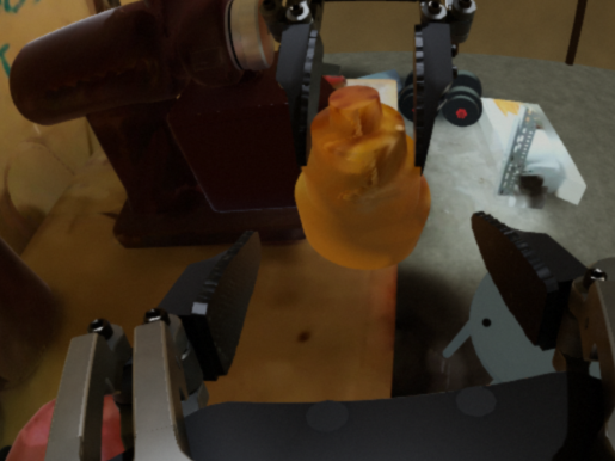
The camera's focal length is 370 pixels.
The grey slotted angle at (537,201) nearer to the lens than the point at (174,141)?
1. Yes
2. No
2.

Please tell me the depth of the point at (500,417) as seen from the camera.
1. 2.0 centimeters
2. 7.9 centimeters
3. 1.0 centimeters
4. 4.0 centimeters
4.

Which is nearer to us in this shot, the point at (71,69) or the point at (498,295)?
1. the point at (71,69)
2. the point at (498,295)
1.

How far is the grey slotted angle at (537,201) to the point at (283,100)?
1. 277.7 centimeters
2. 593.5 centimeters
3. 129.9 centimeters
4. 60.8 centimeters
3.

State how much farther from the camera the point at (229,0) is than the point at (301,180).
1. 7.5 centimeters
2. 12.5 centimeters
1.

Checking: how far is the point at (283,100) from my camera right now?
1. 23.5 centimeters
2. 34.3 centimeters
1.

